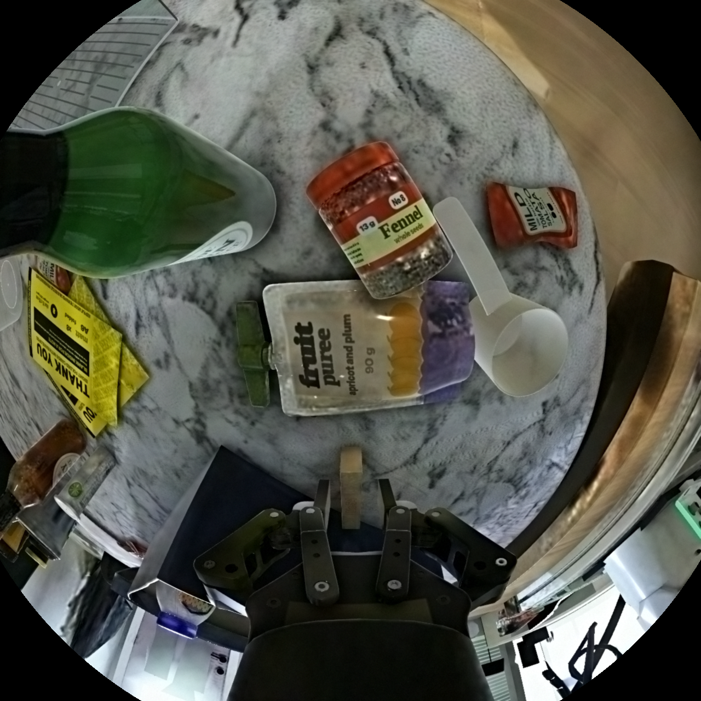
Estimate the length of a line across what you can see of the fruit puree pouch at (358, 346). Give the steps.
Physical size ≈ 11.1 cm
Edge pixels: (262, 351), (474, 341)
Size in the image = sqrt((474 - 262)^2 + (351 - 341)^2) = 212 px
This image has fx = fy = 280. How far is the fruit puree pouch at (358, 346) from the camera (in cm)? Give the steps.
Depth = focal length * physical size / size in the image = 280 * 11.1 / 212 = 14.7 cm
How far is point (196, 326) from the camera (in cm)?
15.8
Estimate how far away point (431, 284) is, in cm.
13.6
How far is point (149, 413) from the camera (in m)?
0.187
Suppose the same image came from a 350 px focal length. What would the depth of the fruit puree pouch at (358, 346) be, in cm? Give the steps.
Depth = focal length * physical size / size in the image = 350 * 11.1 / 212 = 18.3 cm
